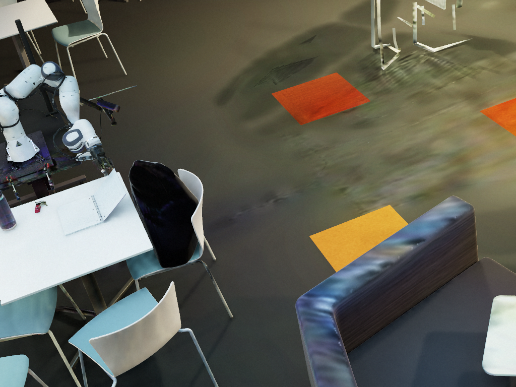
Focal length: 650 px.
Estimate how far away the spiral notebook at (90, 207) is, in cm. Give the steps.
True size ≈ 38.4 cm
Endpoints: (62, 227), (122, 186)
Apparent size = √((122 − 62)² + (227 − 186)²) = 73 px
Distance from the camera = focal length × true size ÷ apparent size = 650 × 38.4 ÷ 73 = 341.9 cm
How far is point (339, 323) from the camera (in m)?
2.804
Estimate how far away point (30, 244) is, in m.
3.364
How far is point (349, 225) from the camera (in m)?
4.253
